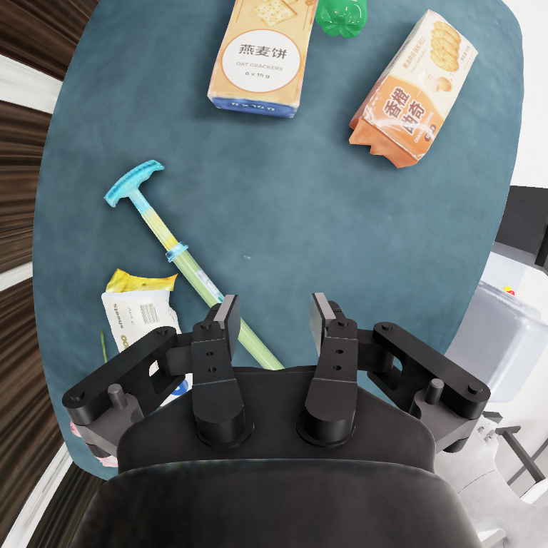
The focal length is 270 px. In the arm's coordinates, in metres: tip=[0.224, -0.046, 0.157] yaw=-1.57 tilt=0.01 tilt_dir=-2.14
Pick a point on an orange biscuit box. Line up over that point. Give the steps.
Orange biscuit box: pixel (414, 95)
Spot straight below the gripper: (273, 246)
Gap right in the picture ≈ 0.165 m
Gap up in the picture ≈ 0.189 m
Picture right, in the arm's axes = (cos(yaw), sin(yaw)) = (cos(-1.57), sin(-1.57)) = (0.001, -1.000)
Picture up, in the arm's axes = (-sin(yaw), cos(yaw)) = (1.000, 0.001)
Move = gap right × picture right + gap up × picture up = 0.165 × (0.001, -1.000) + 0.189 × (1.000, 0.001) = (0.189, -0.165) m
Target = tip + move = (0.224, -0.046) + (0.189, -0.165) = (0.413, -0.211) m
Distance to move = √(0.189² + (-0.165)²) = 0.251 m
Lined up before the move (within 0.02 m)? 0.251 ≥ 0.02, so no
